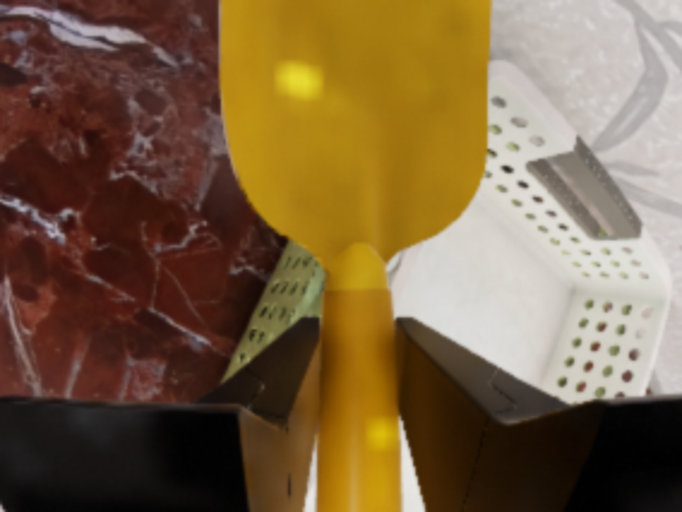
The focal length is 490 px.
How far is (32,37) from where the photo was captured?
223 mm

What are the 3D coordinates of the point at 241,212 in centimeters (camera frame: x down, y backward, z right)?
(-2.6, -28.3, -5.9)

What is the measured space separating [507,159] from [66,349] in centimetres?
25.8

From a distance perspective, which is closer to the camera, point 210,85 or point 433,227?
point 433,227

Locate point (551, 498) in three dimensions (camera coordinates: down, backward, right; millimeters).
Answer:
(25, -44, 23)

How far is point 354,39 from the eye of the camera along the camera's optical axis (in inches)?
4.28

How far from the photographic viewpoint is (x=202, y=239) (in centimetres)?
27.2

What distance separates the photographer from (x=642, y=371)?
259 millimetres

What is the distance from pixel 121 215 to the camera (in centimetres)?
25.0

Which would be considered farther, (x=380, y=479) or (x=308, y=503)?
(x=308, y=503)

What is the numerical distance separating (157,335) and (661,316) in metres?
0.312

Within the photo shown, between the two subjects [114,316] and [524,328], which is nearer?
[114,316]

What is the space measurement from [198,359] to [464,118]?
21.1 centimetres

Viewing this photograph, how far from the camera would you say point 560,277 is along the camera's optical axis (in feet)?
1.083

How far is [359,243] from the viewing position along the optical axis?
0.105m

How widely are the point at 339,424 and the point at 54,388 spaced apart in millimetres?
209

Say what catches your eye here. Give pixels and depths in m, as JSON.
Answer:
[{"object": "green basket", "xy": [553, 186], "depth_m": 0.249}]

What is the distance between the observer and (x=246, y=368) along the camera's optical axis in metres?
0.075
